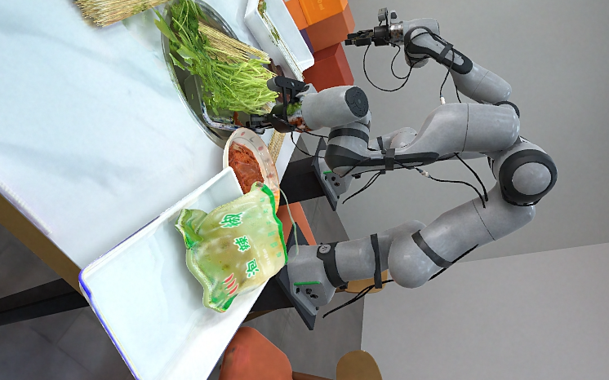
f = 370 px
### What distance is there between point x=280, y=56 and point x=272, y=143, in inches? Reply in plain English.
12.1 in or so.

### Work out how far point x=428, y=26 is from point x=497, y=148. (in inches) Reply in plain English.
It comes to 30.6 in.

### Estimate the distance from the camera to point x=497, y=148. (in inches) Reply in plain English.
Its depth is about 31.7 in.

### Roughly how far is point x=311, y=79 from point x=237, y=155 in the actual scene, in inches? Reply in plain English.
61.5 in

### Compute the depth of point x=237, y=155 in camera coordinates. (in inches) Reply in plain English.
33.7 in from the camera.

### Work out how far point x=272, y=143 is from the camera's viewpoint. (in inches) Reply in plain English.
It's 44.6 in away.

### Point x=280, y=56 is less than 40 in from camera, true? Write 1 for yes and 0 for no.
0

